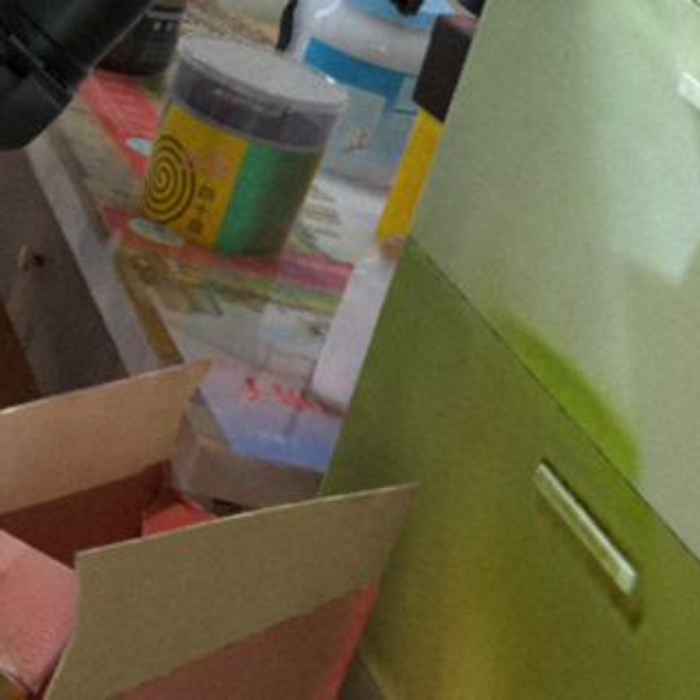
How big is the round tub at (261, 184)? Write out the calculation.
Physical size ~ 12.2 cm
Edge pixels: (155, 137), (308, 191)
Size in pixels = sqrt((308 - 155)**2 + (191 - 137)**2) = 162 px
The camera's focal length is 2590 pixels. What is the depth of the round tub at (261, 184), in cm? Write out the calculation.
Distance = focal length * physical size / size in pixels = 2590 * 12.2 / 162 = 195.0 cm
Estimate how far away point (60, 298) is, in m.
2.057
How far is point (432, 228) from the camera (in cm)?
151.0
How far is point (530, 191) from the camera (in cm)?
141.2
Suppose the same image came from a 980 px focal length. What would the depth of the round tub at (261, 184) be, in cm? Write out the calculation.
Distance = focal length * physical size / size in pixels = 980 * 12.2 / 162 = 73.8 cm
